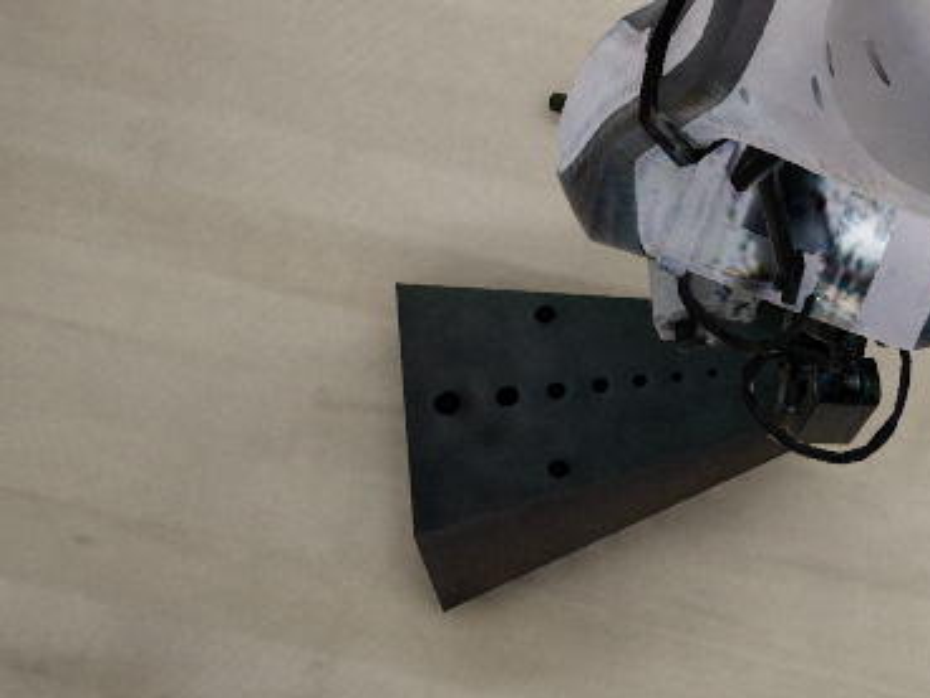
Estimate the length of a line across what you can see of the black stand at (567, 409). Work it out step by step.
True size: about 11.8 cm
Edge pixels: (519, 289), (616, 531)
Size in the image = sqrt((616 - 519)^2 + (531 - 289)^2) = 261 px
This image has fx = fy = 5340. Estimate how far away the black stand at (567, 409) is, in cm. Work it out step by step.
Depth = focal length * true size / size in the image = 5340 * 11.8 / 261 = 241.4 cm
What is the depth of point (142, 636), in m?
2.337
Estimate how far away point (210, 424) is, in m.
2.387
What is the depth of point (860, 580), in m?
2.359
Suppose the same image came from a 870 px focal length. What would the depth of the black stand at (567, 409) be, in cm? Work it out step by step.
Depth = focal length * true size / size in the image = 870 * 11.8 / 261 = 39.3 cm
